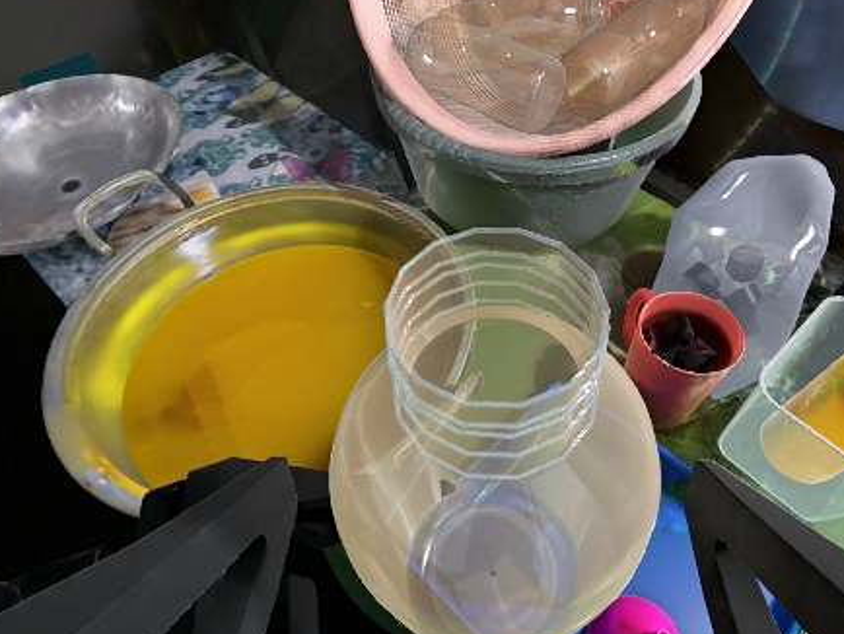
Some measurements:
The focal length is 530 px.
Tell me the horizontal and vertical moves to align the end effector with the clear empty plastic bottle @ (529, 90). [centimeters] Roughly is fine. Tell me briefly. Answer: 3 centimeters right and 4 centimeters up, roughly.
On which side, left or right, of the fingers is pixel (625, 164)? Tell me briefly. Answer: Hmm, right.
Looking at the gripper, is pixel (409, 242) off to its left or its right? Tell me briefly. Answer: Going by the photo, left.
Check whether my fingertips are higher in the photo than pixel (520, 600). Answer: Yes.
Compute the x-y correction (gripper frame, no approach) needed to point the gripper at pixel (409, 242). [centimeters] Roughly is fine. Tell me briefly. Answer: Move the gripper 7 centimeters left and 7 centimeters down.
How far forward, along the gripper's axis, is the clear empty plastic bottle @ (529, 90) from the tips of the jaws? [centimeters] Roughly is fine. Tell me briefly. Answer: I'd say 38 centimeters.
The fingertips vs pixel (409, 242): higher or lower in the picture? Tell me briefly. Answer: The fingertips are lower in the picture.
